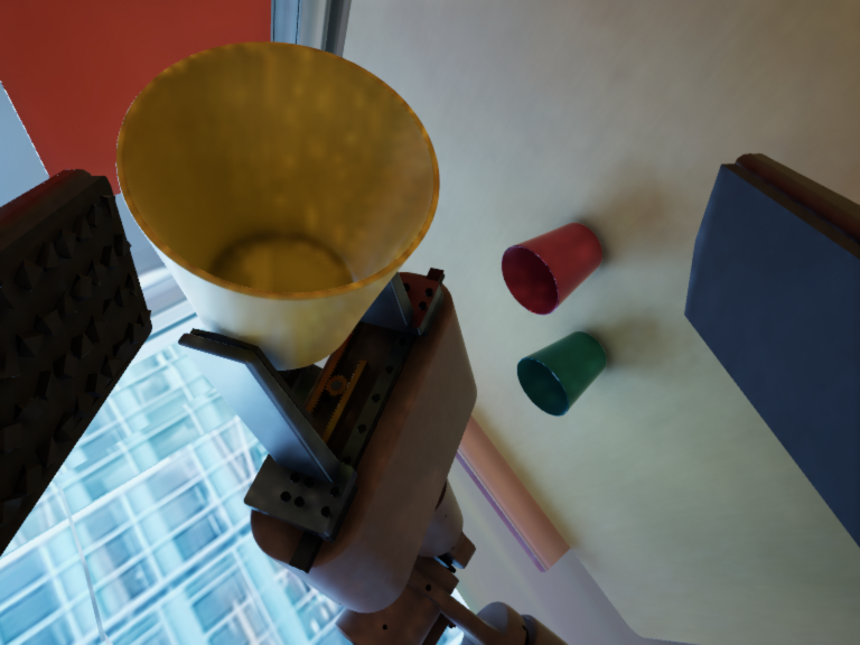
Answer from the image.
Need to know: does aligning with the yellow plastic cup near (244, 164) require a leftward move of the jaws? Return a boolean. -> true
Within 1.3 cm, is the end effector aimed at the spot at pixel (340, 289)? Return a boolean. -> false
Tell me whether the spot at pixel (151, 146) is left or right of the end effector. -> left
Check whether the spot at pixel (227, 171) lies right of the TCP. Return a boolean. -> false
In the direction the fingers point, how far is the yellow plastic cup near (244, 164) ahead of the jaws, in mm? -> roughly 108 mm
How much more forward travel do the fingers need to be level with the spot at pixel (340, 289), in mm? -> roughly 38 mm
